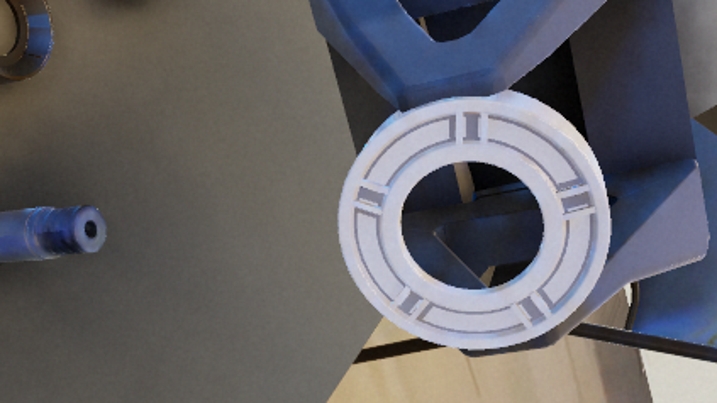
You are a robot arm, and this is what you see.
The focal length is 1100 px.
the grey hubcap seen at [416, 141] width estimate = 3.9 cm
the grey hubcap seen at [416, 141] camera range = 15.6 cm
